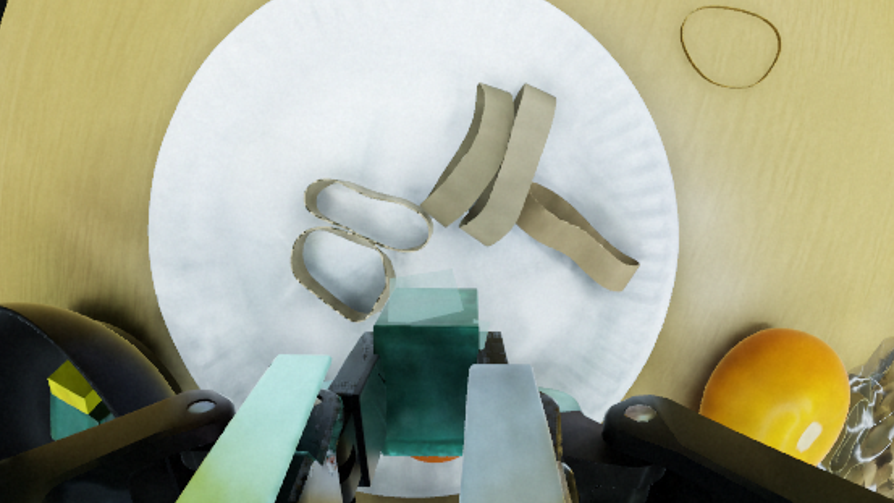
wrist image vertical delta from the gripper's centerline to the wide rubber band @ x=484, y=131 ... 6.4 cm up
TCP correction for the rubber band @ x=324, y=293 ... 5.0 cm to the left and 0.1 cm up
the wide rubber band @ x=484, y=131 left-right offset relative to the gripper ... 1.4 cm to the right
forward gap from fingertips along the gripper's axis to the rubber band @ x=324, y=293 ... 6.7 cm
